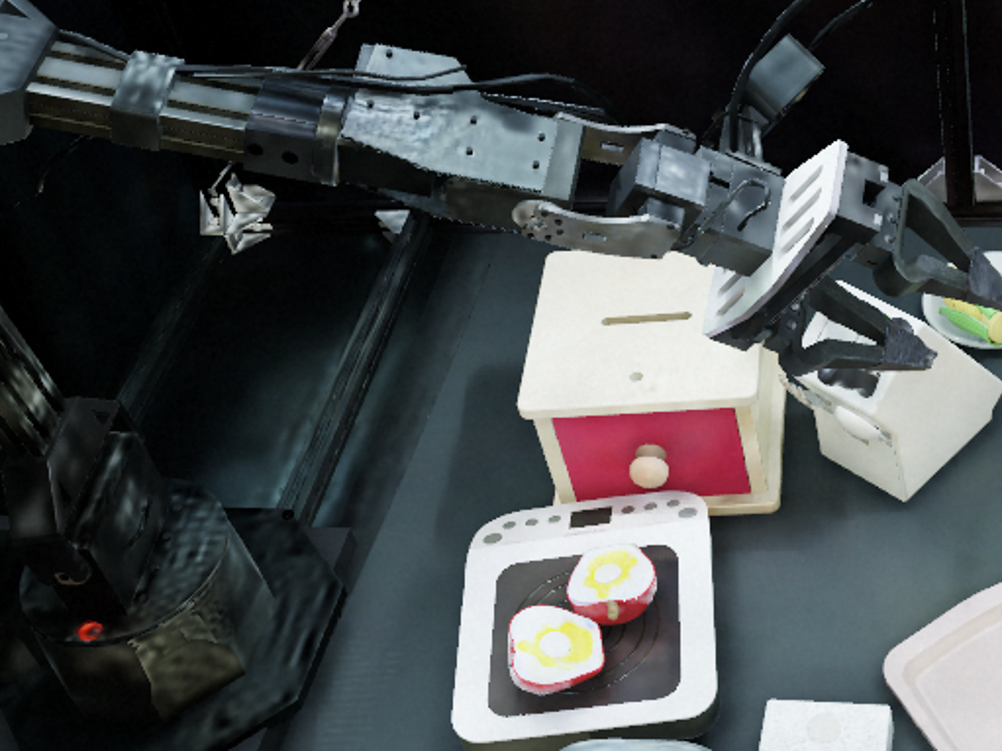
<question>Before I do anything, I need to know how wide the toy half apple seen at x=628, y=579 is. No need to be exact.</question>
<answer>5 cm</answer>
<question>What's the depth of the toy half apple seen at x=628, y=579 in this frame? No need to be exact.</question>
<answer>100 cm</answer>
